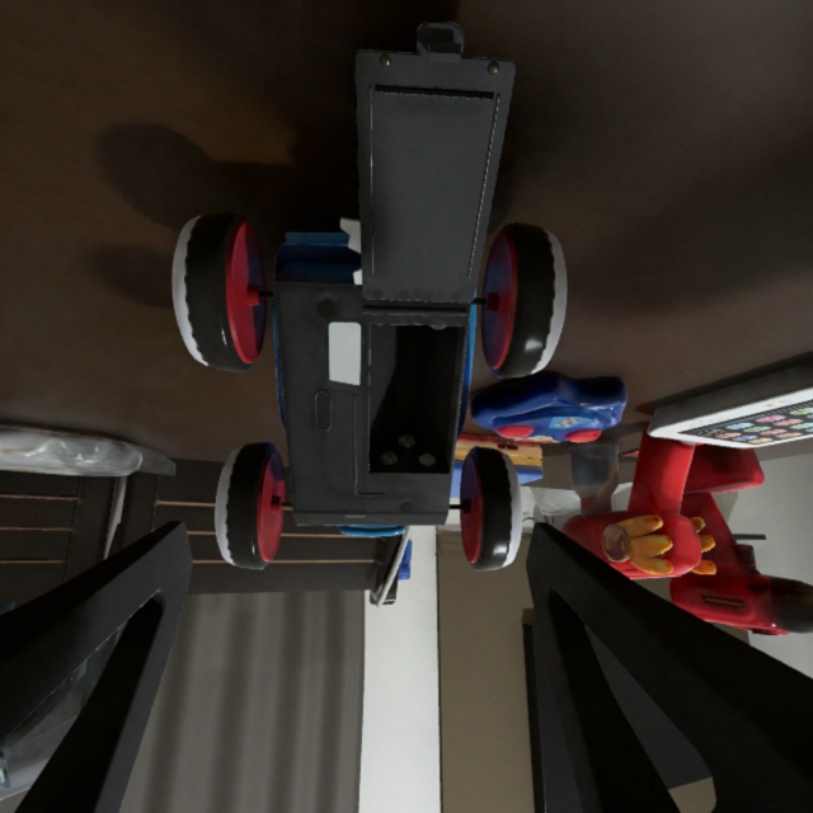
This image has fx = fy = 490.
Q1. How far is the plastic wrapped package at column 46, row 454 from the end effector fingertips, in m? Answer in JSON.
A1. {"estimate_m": 0.449}

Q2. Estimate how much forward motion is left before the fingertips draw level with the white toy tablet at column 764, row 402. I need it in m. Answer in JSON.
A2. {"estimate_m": 0.176}

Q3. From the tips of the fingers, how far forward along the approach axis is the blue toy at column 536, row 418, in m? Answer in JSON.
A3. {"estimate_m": 0.197}

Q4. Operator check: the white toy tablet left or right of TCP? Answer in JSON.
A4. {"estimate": "right"}

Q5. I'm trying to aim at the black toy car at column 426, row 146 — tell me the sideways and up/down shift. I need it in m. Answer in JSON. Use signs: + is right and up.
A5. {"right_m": 0.017, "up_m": 0.082}

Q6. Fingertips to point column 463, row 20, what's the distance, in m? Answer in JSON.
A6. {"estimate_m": 0.122}

